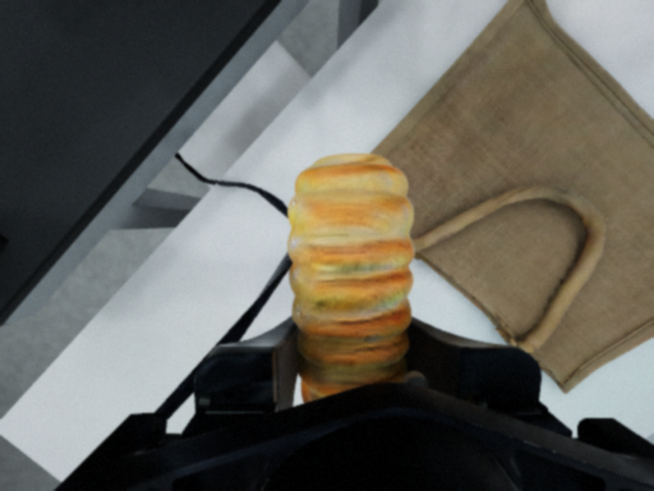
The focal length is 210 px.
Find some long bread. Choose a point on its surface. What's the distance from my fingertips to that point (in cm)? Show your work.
Where the fingertips would meet: pixel (348, 329), depth: about 13.6 cm
Long bread: pixel (354, 265), depth: about 9.7 cm
Ahead = object depth - fingertip depth = 9.7 - 13.6 = -3.9 cm
Right of the fingertips: about -0.1 cm
Down from the fingertips: about -4.5 cm
Straight-line distance = sqrt(ahead^2 + right^2 + down^2) = sqrt((-3.9)^2 + (-0.1)^2 + (-4.5)^2) = 6.0 cm
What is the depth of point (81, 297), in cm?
105.0
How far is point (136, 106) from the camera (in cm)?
17.1
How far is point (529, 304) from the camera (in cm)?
24.9
